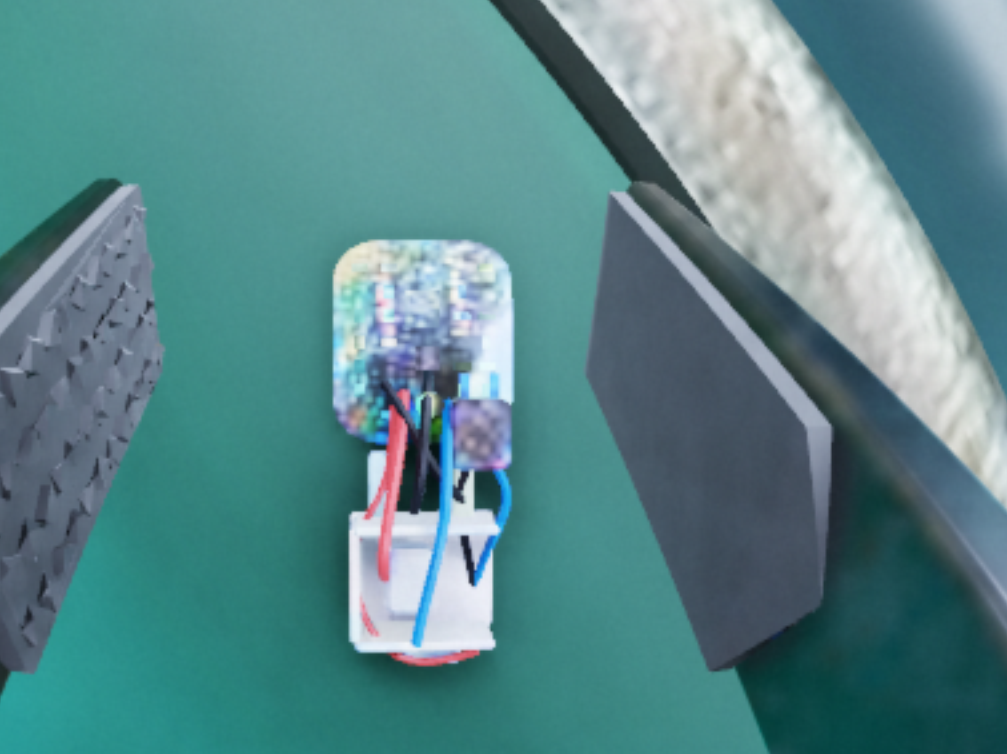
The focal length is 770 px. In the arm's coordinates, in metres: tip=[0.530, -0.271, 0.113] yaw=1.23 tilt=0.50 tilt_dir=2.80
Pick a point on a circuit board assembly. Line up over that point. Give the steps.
Circuit board assembly: at (443, 345)
Going straight down, the gripper lands at: (374, 309)
Offset right in the picture ≈ 0.015 m
Offset up in the picture ≈ -0.007 m
Picture right, in the arm's axes = (cos(yaw), sin(yaw)) = (cos(1.23), sin(1.23)) = (0.334, 0.942)
Picture up, in the arm's axes = (-sin(yaw), cos(yaw)) = (-0.942, 0.334)
Move = offset right · picture right + offset up · picture up = 0.015 · (0.334, 0.942) + (-0.007) · (-0.942, 0.334) = (0.012, 0.012) m
New position = tip + move = (0.530, -0.271) + (0.012, 0.012) = (0.542, -0.259) m
Distance to move = √(0.012² + 0.012²) = 0.017 m
Lined up to begin with (within 0.02 m)? 0.017 < 0.02, so yes
